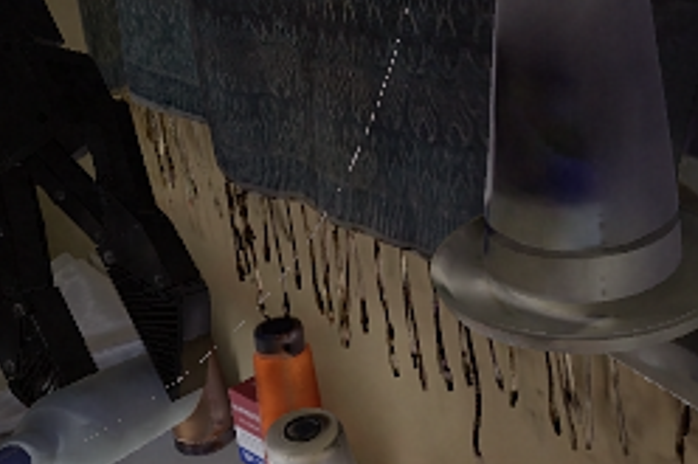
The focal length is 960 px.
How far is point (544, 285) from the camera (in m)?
0.278
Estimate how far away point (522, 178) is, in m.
0.277
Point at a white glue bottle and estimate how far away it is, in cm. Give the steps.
Location: (128, 395)
Edges: (75, 382), (119, 460)
Size in the image = √((119 - 75)² + (460 - 382)²) = 90 px
Real size ≈ 3.5 cm
Distance from the camera = focal length · real size / size in the image = 960 · 3.5 / 90 = 37.3 cm
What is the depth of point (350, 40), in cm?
45.0
